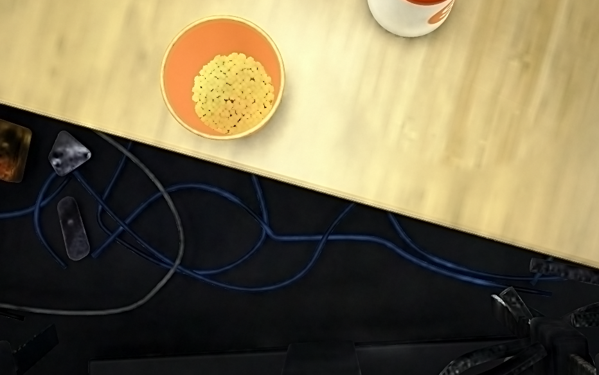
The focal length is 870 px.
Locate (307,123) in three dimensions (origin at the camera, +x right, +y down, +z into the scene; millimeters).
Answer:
(3, -25, 338)

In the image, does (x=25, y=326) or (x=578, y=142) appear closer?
(x=578, y=142)

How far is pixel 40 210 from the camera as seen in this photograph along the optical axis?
1084 mm

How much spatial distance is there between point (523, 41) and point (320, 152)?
9.0cm

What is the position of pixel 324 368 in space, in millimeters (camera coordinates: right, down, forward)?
(24, 179, 858)

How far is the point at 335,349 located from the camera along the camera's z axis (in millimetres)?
976

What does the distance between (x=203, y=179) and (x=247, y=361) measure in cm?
22.9

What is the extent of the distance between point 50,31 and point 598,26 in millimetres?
213

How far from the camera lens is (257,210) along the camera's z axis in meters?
1.083

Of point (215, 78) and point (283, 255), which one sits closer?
point (215, 78)

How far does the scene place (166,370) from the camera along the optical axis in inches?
41.21

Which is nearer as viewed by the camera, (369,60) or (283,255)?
(369,60)

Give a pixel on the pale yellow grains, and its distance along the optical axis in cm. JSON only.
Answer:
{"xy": [257, 81], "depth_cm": 32.9}

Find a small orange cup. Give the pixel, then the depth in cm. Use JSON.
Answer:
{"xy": [178, 71], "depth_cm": 30.5}

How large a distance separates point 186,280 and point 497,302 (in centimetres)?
59.1

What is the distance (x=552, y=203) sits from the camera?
338 mm

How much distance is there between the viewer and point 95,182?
3.557ft

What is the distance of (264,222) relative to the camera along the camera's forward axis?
106.9 centimetres

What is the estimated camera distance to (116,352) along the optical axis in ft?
3.546
